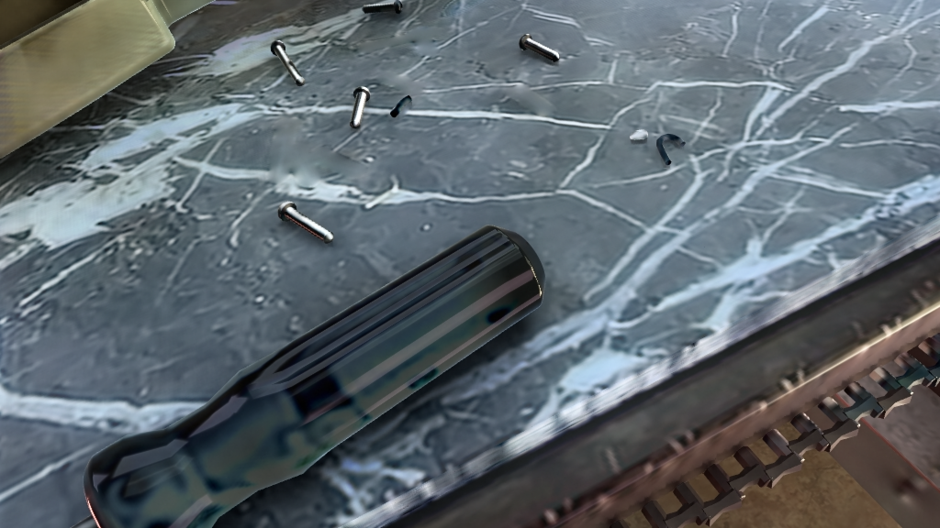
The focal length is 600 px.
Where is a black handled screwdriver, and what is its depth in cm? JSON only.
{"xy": [483, 281], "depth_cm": 10.5}
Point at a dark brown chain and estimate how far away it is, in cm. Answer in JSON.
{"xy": [843, 426], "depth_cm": 12.7}
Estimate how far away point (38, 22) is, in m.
0.183
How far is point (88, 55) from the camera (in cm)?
17.2
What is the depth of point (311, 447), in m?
0.094
